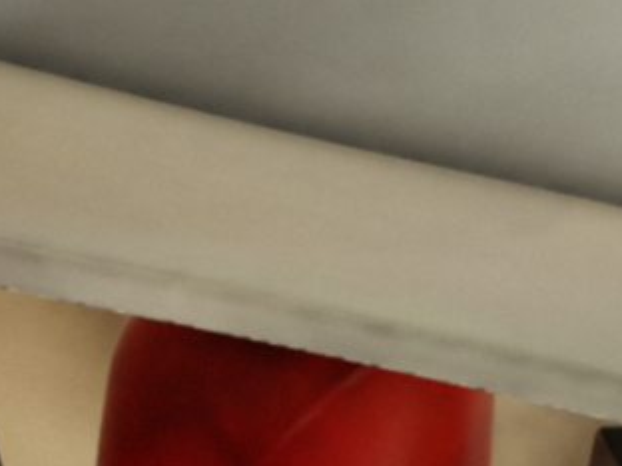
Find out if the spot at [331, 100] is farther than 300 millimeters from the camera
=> No
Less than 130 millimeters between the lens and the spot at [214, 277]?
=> Yes
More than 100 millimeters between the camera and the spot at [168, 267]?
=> No
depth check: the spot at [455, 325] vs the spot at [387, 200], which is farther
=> The spot at [387, 200]
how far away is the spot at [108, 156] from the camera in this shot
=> Roughly 105 millimeters
